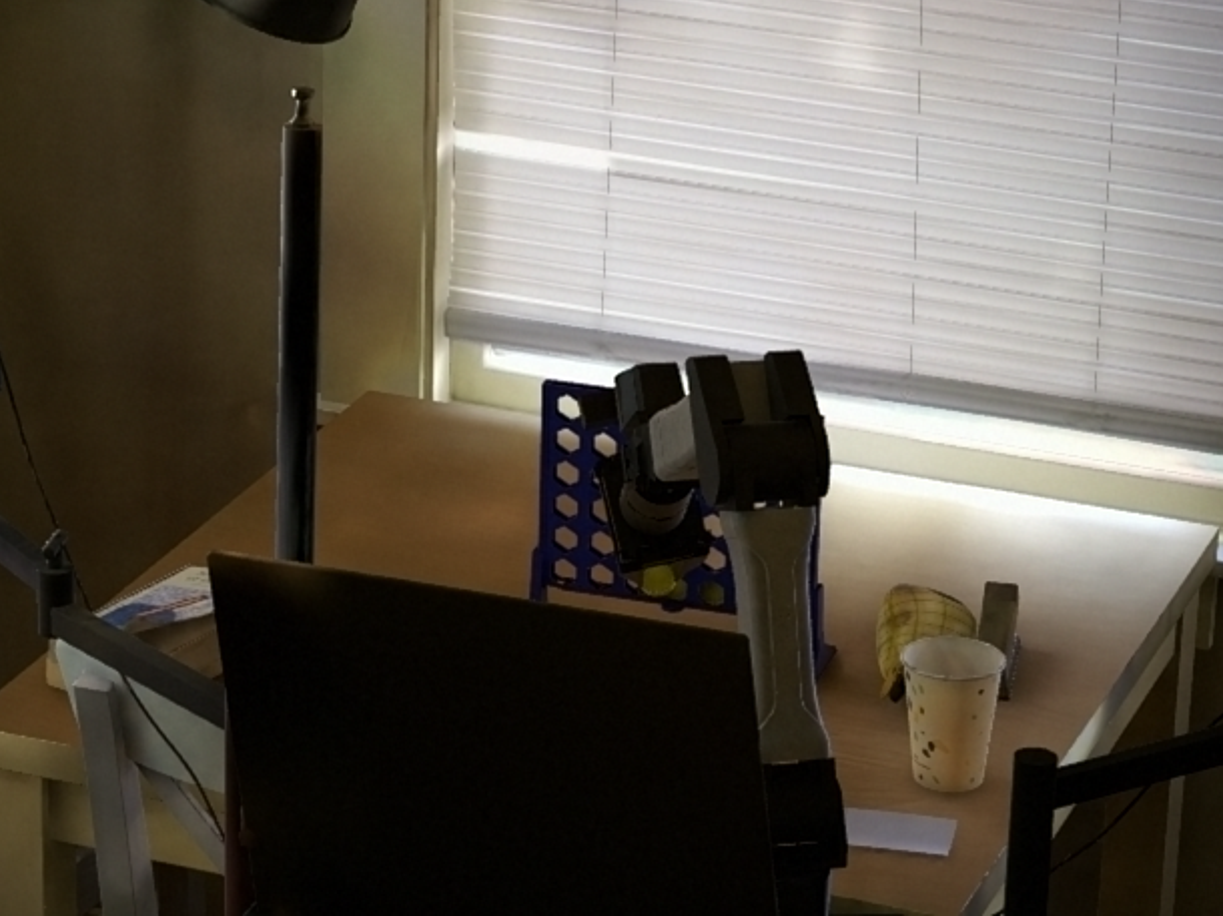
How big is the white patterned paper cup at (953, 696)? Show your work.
Real span: about 13.2 cm
Opposite edges: (953, 637), (953, 791)
Span in pixels = 791 - 637 = 154 px
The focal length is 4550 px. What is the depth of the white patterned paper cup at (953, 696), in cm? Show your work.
Depth = focal length * real span / span in pixels = 4550 * 13.2 / 154 = 390.0 cm
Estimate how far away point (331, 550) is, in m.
4.32
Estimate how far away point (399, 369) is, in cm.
473.9
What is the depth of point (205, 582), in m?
4.10
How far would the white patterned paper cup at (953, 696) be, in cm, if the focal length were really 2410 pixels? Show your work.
Depth = focal length * real span / span in pixels = 2410 * 13.2 / 154 = 206.6 cm
